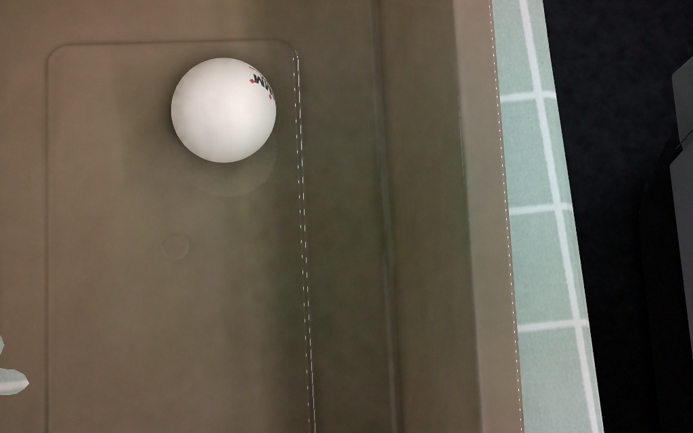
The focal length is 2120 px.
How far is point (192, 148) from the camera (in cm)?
80.9
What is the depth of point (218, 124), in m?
0.797
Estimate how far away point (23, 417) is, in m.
0.793
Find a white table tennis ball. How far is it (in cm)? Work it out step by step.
Pixel: (209, 110)
Edges: (171, 110), (275, 110)
Apparent span = 275 - 171 = 104 px
True span ≈ 4.0 cm
Depth = focal length × true span / apparent span = 2120 × 4.0 / 104 = 81.5 cm
